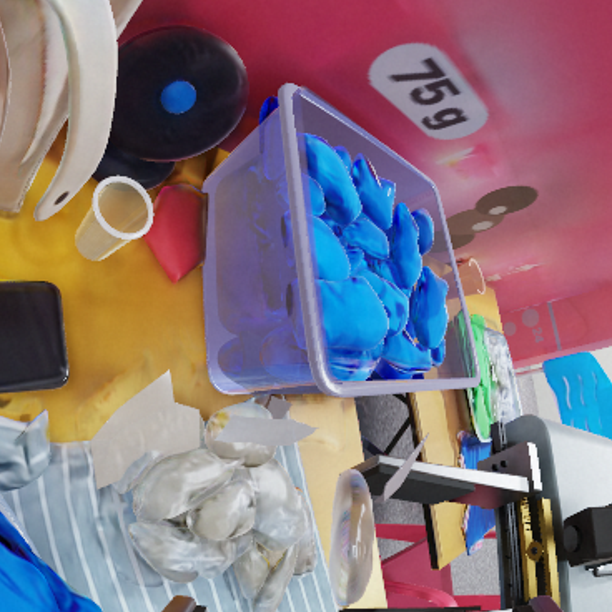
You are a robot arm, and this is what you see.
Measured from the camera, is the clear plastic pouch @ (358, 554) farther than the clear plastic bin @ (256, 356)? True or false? False
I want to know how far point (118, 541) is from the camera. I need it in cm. 28.1 centimeters.
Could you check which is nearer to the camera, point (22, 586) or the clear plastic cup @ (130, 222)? Pretty sure it's point (22, 586).
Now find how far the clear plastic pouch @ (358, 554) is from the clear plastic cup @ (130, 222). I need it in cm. About 31.5 centimeters, straight-line.
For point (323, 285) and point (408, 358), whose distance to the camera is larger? Point (408, 358) is further.
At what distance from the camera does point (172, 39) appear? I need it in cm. 29.5 centimeters or so.
